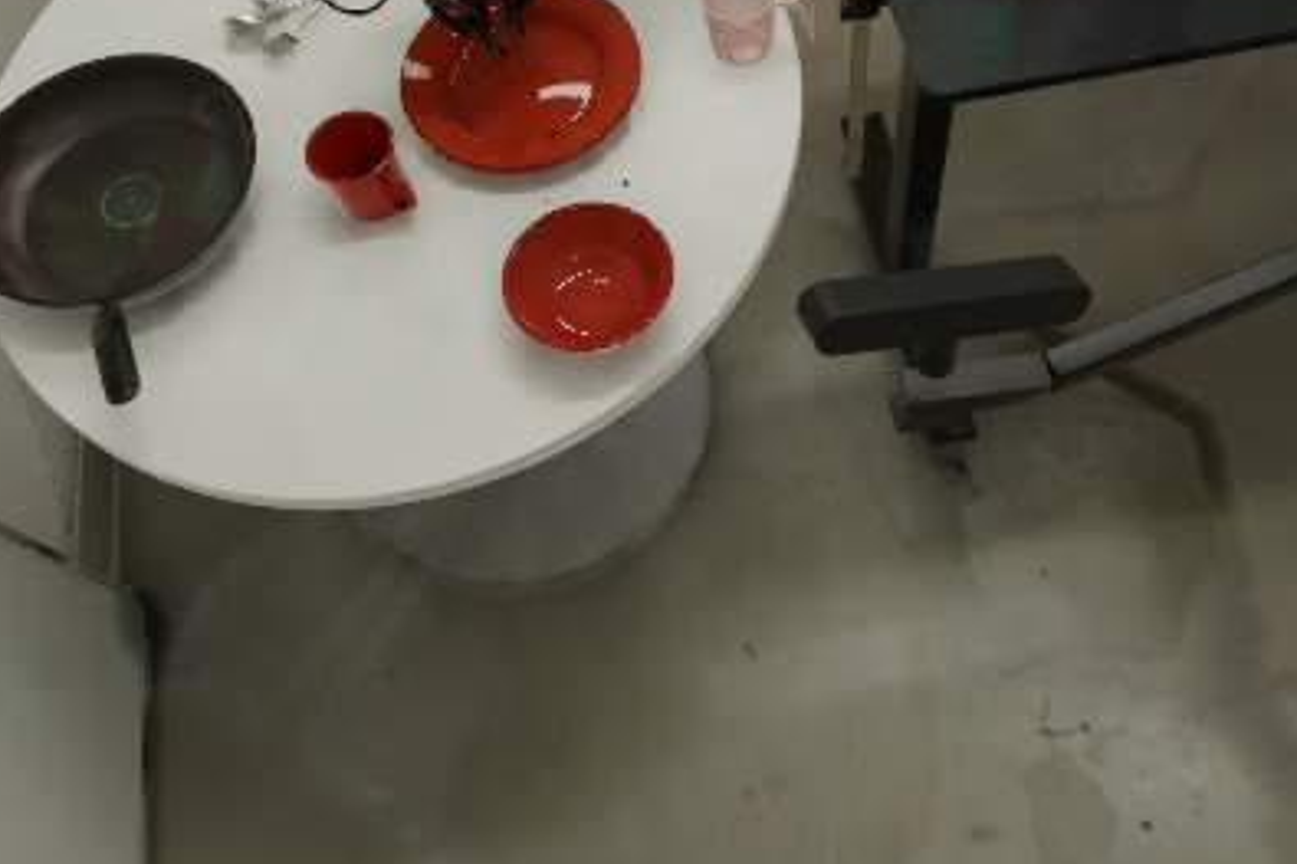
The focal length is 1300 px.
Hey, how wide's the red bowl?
0.16m
